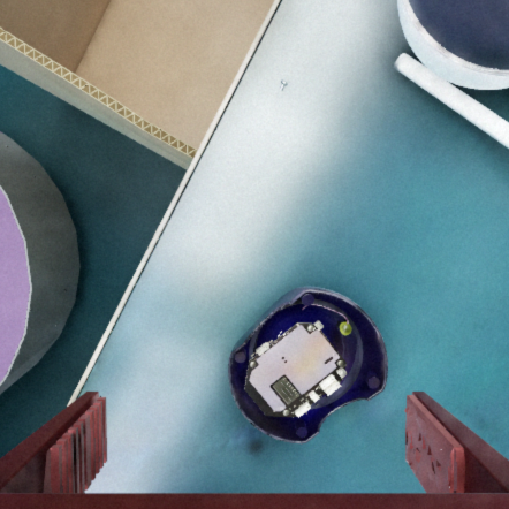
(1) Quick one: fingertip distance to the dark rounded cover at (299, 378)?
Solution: 19.9 cm
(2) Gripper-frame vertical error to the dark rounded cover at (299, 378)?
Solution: 3.7 cm down
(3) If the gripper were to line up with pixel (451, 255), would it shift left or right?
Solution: Right
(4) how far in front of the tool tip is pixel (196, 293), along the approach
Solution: 22.2 cm
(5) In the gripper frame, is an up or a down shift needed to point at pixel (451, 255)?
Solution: Up
